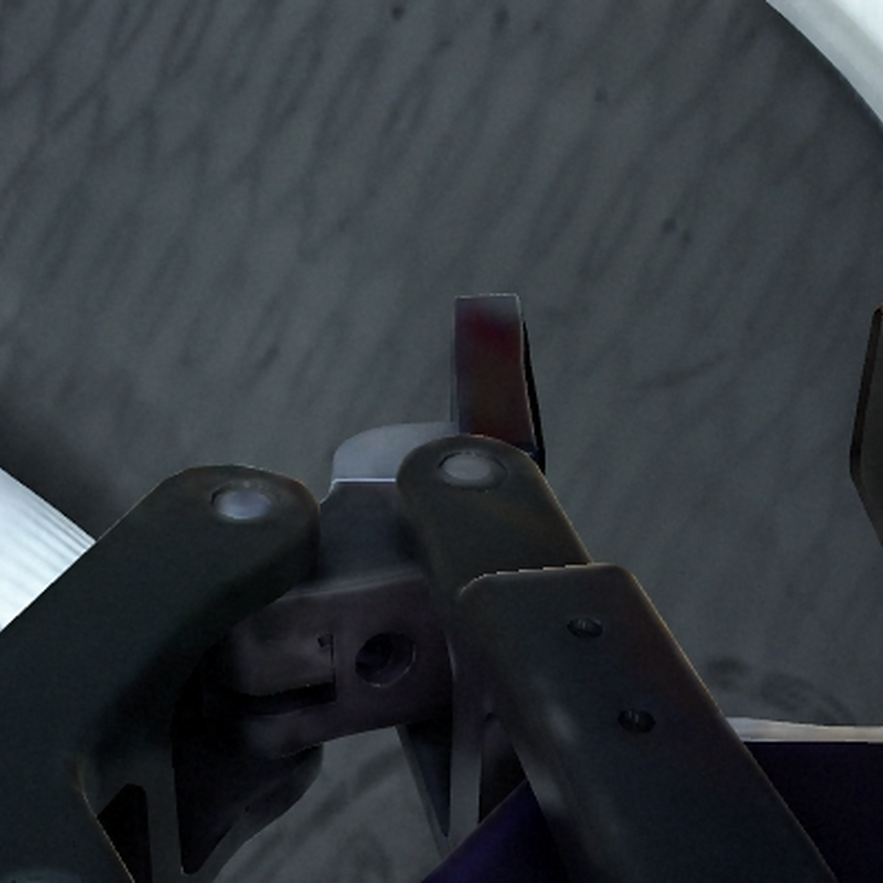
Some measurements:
### would 0.06 m of forward travel leave the gripper short of pixel 111,305
(A) No
(B) Yes
(B) Yes

### I'm aiming for pixel 111,305: left or right from here?
(A) right
(B) left
(B) left

